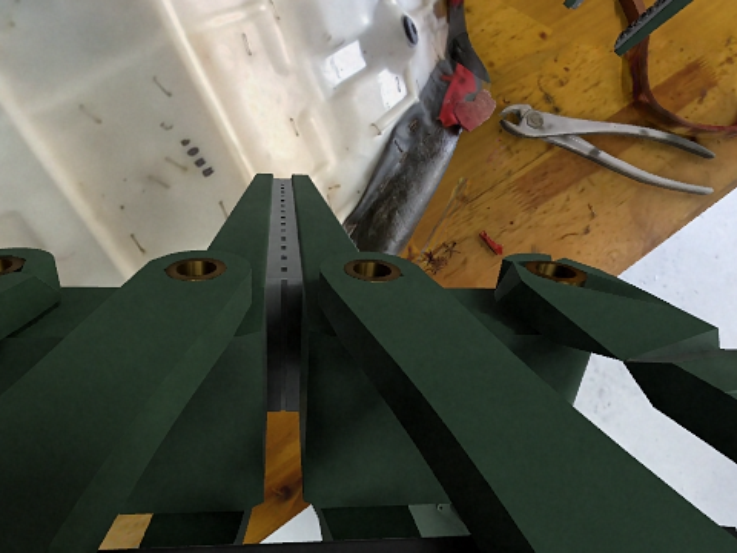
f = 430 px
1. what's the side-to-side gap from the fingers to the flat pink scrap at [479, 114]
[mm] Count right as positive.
140
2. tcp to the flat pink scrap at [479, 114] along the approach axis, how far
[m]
0.203
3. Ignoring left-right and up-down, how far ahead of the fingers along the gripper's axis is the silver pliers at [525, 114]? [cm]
25.5
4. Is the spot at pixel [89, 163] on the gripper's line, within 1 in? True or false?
False.
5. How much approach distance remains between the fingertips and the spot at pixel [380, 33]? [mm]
175
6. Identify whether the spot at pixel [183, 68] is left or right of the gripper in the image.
left
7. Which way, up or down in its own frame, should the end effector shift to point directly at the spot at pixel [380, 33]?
up
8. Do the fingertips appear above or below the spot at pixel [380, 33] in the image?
Below.
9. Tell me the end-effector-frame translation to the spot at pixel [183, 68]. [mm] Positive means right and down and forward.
-36, -39, 70
